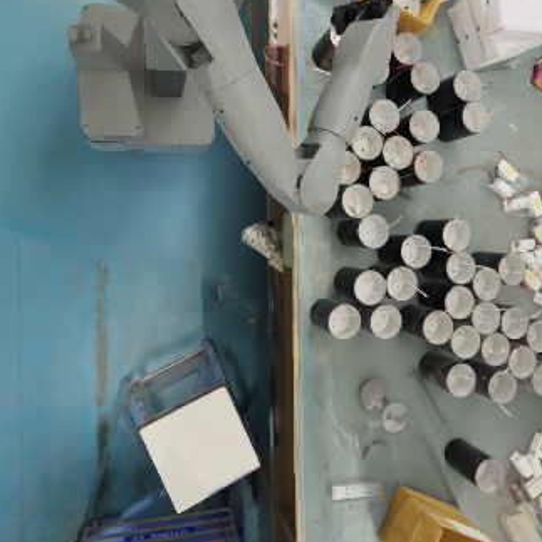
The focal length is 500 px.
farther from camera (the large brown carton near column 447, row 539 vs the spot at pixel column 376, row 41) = large brown carton near column 447, row 539
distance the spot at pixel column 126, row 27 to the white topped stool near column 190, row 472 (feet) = 5.0
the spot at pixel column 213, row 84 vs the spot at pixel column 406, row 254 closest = spot at pixel column 213, row 84
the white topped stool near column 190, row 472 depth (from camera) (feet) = 5.5
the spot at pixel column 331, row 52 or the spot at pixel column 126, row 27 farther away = spot at pixel column 126, row 27
